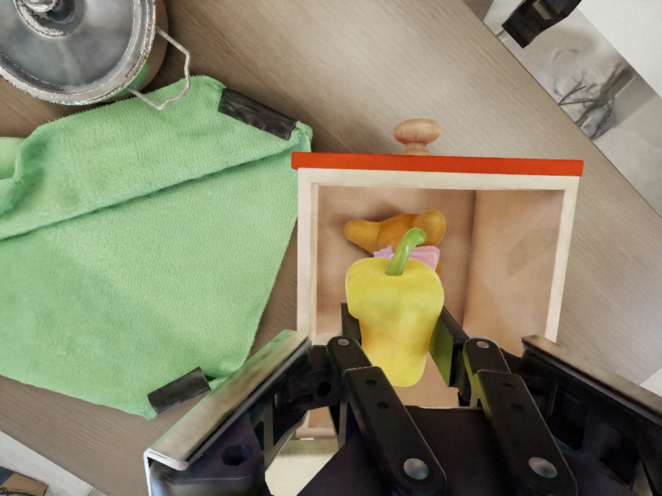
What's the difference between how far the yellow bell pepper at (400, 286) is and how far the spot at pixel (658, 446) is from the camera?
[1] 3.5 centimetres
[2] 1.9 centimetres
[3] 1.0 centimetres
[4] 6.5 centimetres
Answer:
4
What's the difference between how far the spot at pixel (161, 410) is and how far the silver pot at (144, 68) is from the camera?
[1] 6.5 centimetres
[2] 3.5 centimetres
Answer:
1
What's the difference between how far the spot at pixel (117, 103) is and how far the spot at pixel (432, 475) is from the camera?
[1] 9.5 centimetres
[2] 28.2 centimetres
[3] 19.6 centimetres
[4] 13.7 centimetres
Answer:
4
